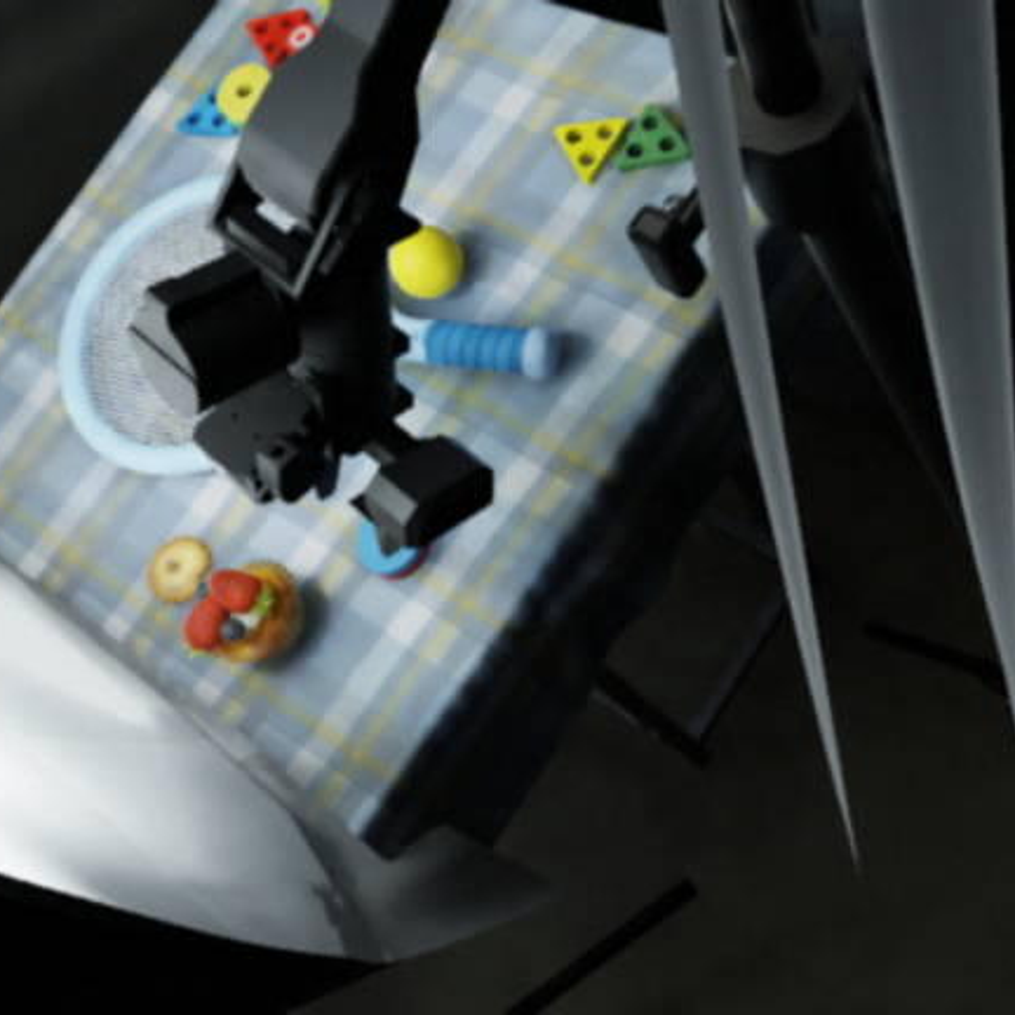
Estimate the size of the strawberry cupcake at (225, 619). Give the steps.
Real span: about 7.2 cm
Edge pixels: (183, 633), (300, 597)
Span in the image = sqrt((300 - 183)^2 + (633 - 597)^2) = 122 px
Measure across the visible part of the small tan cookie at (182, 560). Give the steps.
Real span: about 4.6 cm
Edge pixels: (159, 599), (196, 538)
Span in the image = sqrt((196 - 159)^2 + (599 - 538)^2) = 71 px
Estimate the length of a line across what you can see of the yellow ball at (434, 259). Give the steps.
Real span: about 4.7 cm
Edge pixels: (397, 283), (458, 245)
Span in the image = sqrt((458 - 397)^2 + (283 - 245)^2) = 72 px
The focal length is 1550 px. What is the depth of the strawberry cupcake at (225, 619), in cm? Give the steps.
Depth = focal length * real span / span in the image = 1550 * 7.2 / 122 = 91.5 cm
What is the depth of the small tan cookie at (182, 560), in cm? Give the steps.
Depth = focal length * real span / span in the image = 1550 * 4.6 / 71 = 100.4 cm
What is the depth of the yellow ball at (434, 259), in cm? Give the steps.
Depth = focal length * real span / span in the image = 1550 * 4.7 / 72 = 101.2 cm
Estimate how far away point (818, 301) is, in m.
1.058
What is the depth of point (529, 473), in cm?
96.3
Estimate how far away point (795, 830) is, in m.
1.592
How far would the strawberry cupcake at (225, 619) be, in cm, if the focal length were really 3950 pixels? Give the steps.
Depth = focal length * real span / span in the image = 3950 * 7.2 / 122 = 233.1 cm
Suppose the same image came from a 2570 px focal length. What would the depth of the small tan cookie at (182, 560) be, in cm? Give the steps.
Depth = focal length * real span / span in the image = 2570 * 4.6 / 71 = 166.5 cm
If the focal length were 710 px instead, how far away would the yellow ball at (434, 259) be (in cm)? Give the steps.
Depth = focal length * real span / span in the image = 710 * 4.7 / 72 = 46.3 cm
